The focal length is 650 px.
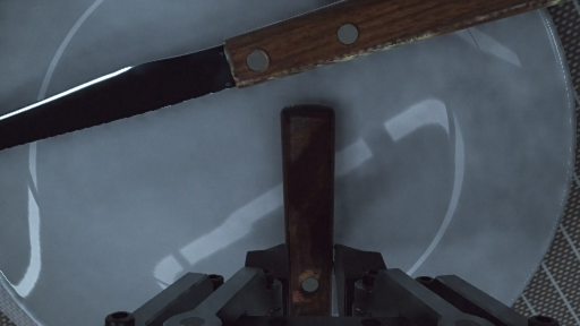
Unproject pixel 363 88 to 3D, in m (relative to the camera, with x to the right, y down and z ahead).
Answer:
(0.024, -0.024, 0.213)

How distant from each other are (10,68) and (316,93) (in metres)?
0.098

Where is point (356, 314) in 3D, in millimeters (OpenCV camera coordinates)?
(17, 39, 167)

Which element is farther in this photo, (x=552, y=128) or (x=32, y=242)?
(x=32, y=242)

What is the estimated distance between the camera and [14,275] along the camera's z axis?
0.230 meters

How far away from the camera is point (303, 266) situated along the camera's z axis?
22.5 centimetres

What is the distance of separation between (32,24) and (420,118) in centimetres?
12.7

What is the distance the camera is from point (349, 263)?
0.187m

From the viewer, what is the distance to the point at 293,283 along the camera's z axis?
0.744ft

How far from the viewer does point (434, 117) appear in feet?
0.711

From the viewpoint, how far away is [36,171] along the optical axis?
223mm

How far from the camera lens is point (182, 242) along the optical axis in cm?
23.7

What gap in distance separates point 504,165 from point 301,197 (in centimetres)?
7.0

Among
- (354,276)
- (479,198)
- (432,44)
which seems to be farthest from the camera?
(479,198)

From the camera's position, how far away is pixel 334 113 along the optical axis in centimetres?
20.9

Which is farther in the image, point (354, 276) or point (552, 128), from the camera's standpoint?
point (552, 128)

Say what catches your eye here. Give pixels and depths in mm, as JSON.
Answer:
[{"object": "brown wooden handled knife", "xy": [289, 44], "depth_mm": 184}]

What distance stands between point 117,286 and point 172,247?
0.027 meters
